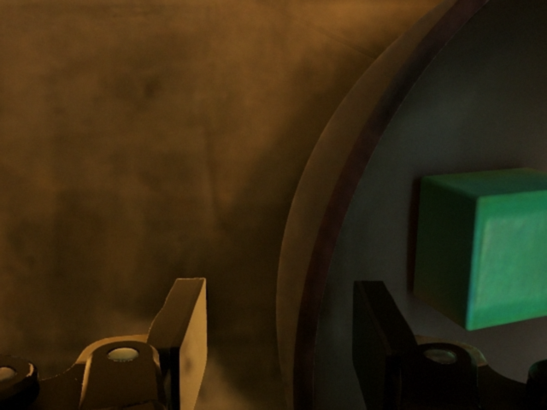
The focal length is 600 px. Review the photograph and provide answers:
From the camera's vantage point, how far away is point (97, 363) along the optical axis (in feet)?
0.31

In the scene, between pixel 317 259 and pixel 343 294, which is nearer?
pixel 317 259

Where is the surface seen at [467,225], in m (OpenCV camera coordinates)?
(0.050, 0.005, 0.154)

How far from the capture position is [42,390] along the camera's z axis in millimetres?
98

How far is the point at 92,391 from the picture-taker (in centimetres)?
8.6

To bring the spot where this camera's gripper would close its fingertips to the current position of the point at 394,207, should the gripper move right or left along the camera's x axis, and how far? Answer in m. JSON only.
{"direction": "right", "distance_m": 0.034}

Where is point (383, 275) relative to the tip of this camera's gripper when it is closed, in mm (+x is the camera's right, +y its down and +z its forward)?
(31, -6, 32)

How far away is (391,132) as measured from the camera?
0.16 m

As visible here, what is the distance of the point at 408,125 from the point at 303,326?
8.5 centimetres

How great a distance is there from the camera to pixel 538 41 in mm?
165

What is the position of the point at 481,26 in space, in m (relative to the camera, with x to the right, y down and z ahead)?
(0.053, -0.045, 0.152)

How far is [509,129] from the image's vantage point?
18.2 centimetres

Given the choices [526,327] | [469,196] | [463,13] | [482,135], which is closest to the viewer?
[463,13]

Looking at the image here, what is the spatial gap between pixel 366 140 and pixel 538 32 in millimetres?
95

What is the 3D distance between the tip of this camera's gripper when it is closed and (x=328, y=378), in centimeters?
3.0

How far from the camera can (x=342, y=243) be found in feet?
0.54

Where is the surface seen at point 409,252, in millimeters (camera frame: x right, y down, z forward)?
(41, 14, 181)

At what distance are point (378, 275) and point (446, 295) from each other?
2.1 cm

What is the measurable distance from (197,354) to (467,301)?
0.248 feet

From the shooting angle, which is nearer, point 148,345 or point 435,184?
point 148,345

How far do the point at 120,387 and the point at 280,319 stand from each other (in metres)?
0.04

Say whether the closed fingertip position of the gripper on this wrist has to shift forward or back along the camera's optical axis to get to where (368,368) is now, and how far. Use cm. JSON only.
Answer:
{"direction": "back", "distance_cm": 2.3}

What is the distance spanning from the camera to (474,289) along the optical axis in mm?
155

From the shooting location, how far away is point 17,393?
89 millimetres

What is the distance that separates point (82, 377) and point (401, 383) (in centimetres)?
5.3

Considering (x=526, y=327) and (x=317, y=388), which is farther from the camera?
(x=526, y=327)

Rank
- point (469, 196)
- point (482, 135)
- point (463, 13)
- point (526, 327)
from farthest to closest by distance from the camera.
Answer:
point (526, 327) > point (482, 135) > point (469, 196) > point (463, 13)
